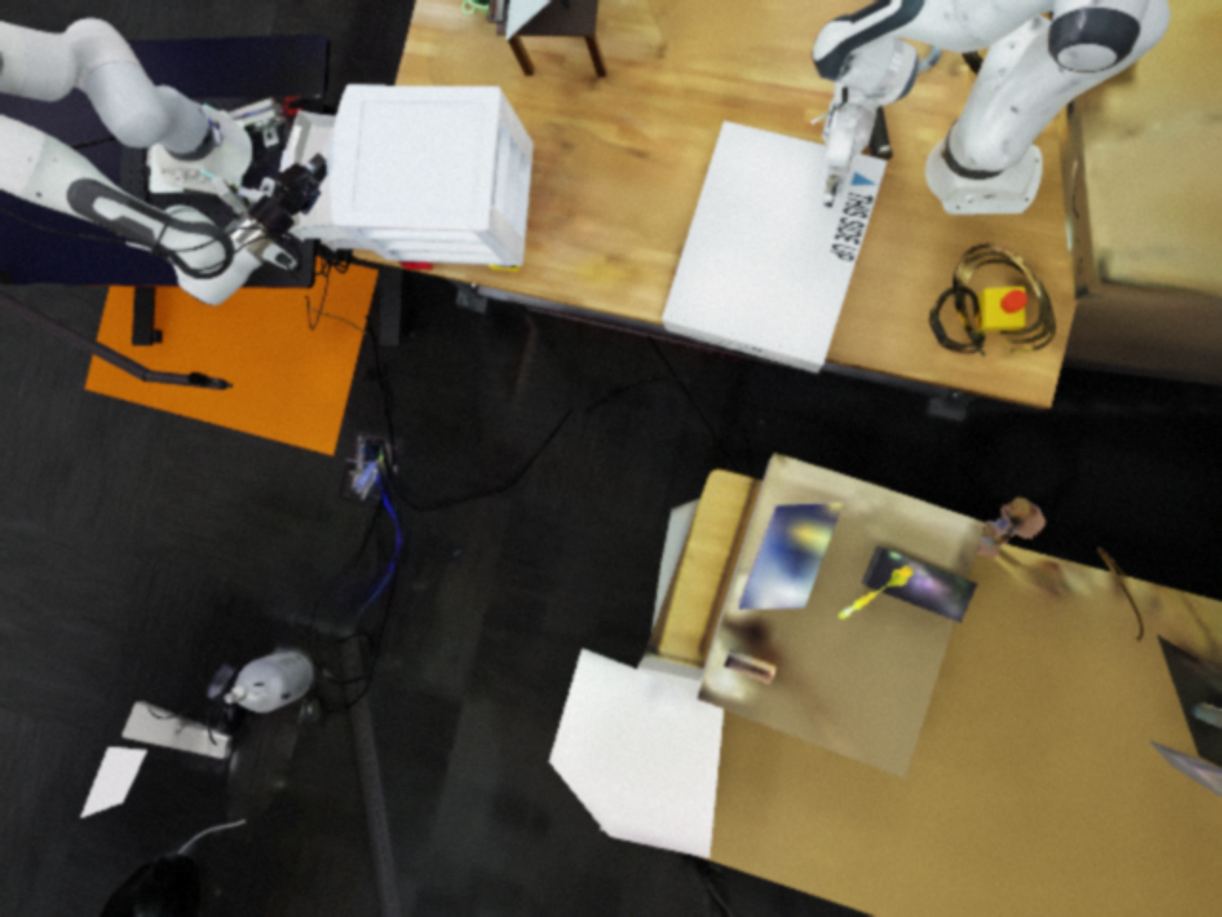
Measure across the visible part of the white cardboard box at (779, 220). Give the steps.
Physical size ≈ 43.3 cm
Edges: (739, 351), (805, 140)
Size in pixels = √((805 − 739)² + (351 − 140)²) = 221 px
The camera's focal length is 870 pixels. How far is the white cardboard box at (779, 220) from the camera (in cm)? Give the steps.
Distance from the camera = focal length × physical size ÷ size in pixels = 870 × 43.3 ÷ 221 = 170.5 cm
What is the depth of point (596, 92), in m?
1.90
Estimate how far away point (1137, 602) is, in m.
1.63
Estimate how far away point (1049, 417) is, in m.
2.41
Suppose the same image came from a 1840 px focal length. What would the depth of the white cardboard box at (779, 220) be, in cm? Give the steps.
Distance from the camera = focal length × physical size ÷ size in pixels = 1840 × 43.3 ÷ 221 = 360.5 cm
